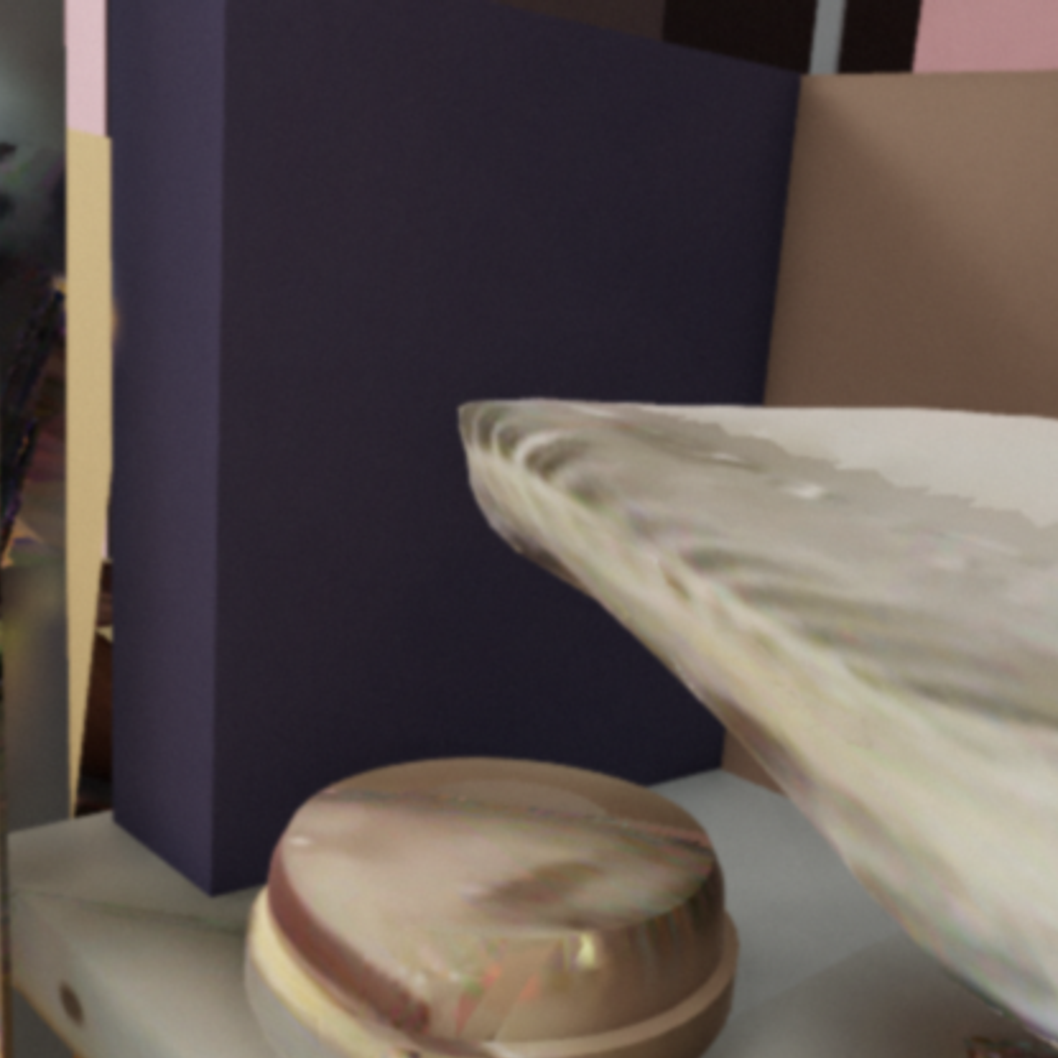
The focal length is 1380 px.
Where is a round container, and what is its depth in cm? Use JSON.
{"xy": [419, 952], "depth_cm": 32.5}
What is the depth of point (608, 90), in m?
0.45
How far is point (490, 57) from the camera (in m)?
0.41
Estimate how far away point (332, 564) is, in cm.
42.3
